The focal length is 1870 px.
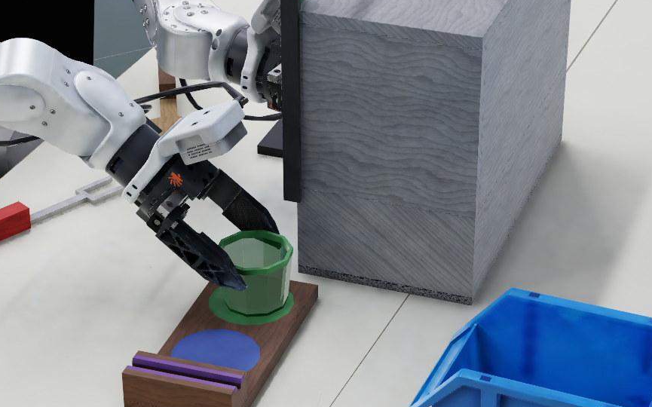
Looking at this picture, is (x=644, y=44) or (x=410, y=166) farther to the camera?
(x=644, y=44)

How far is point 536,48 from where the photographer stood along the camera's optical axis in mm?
1537

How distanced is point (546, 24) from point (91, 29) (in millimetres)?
1396

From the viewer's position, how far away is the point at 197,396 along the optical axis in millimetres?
1319

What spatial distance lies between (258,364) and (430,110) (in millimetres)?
229

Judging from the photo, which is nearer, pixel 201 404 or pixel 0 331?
pixel 201 404

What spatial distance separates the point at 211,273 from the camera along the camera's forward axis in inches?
55.59

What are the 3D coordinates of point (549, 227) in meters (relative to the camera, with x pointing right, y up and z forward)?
(0.189, -0.020, 1.576)

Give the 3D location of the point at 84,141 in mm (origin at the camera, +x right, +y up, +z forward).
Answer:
(-185, 47, 1423)

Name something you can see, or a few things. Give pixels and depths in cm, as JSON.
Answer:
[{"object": "brown wooden stand", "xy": [214, 384], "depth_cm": 131.8}]

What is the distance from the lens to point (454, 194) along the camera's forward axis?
1.43 m

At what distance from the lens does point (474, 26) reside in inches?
54.02

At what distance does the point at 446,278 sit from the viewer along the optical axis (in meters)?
1.47

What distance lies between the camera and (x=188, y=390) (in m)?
1.32

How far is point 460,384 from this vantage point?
49.39 inches

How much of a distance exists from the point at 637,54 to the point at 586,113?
14.4 centimetres

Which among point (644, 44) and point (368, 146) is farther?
point (644, 44)

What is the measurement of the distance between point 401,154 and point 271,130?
0.997 feet
